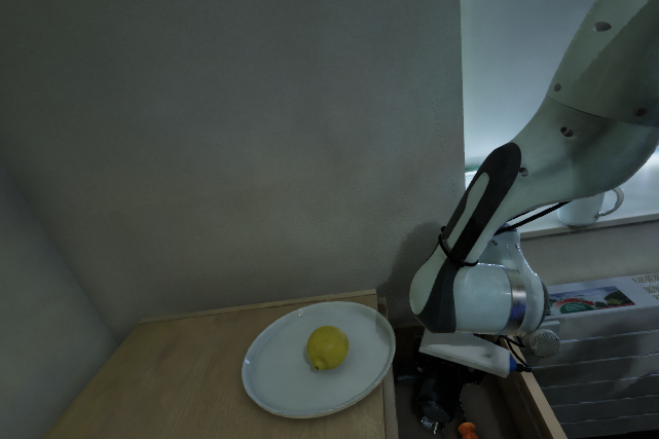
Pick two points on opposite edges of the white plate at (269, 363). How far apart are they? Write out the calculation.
Physical size ~ 26.3 cm
Opposite edges: (243, 384), (394, 334)
Size in pixels = sqrt((394 - 243)**2 + (384 - 334)**2) = 159 px
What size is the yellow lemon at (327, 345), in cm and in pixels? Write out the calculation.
Physical size ~ 6.8 cm
Opposite edges: (327, 326), (327, 369)
Size in pixels = 369 - 326 = 43 px
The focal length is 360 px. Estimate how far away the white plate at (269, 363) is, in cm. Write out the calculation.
Depth = focal length * physical size / size in pixels = 360 * 26.3 / 159 = 59.5 cm
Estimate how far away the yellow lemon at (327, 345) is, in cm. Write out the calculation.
Depth = focal length * physical size / size in pixels = 360 * 6.8 / 43 = 56.9 cm
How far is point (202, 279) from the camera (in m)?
0.885
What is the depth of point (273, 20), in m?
0.631
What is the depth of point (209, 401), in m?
0.579
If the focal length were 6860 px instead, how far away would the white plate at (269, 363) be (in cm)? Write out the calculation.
Depth = focal length * physical size / size in pixels = 6860 * 26.3 / 159 = 1134.7 cm
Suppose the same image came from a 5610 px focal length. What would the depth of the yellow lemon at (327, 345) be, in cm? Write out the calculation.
Depth = focal length * physical size / size in pixels = 5610 * 6.8 / 43 = 887.2 cm
